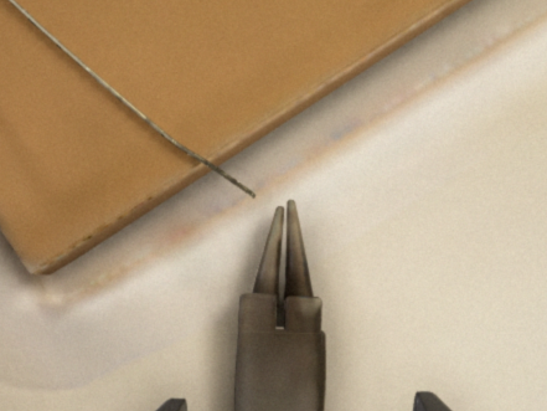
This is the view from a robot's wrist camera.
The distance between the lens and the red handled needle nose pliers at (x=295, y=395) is 11.7cm.
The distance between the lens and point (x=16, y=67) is 12.5cm.
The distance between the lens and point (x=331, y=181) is 13.1cm.
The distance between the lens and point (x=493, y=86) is 13.2cm.
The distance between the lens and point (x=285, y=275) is 12.4cm.
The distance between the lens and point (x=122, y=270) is 12.9cm.
